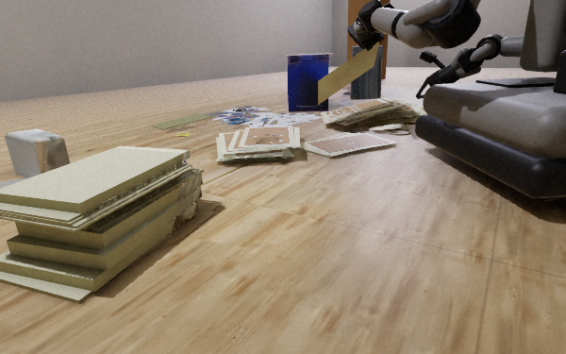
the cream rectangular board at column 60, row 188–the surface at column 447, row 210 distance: 65 cm.
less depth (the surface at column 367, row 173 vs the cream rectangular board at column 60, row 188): The cream rectangular board at column 60, row 188.
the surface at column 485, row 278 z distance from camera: 49 cm.
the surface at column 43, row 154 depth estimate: 89 cm.
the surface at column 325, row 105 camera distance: 174 cm.
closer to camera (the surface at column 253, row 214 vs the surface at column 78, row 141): The surface at column 253, row 214.
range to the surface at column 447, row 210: 68 cm.
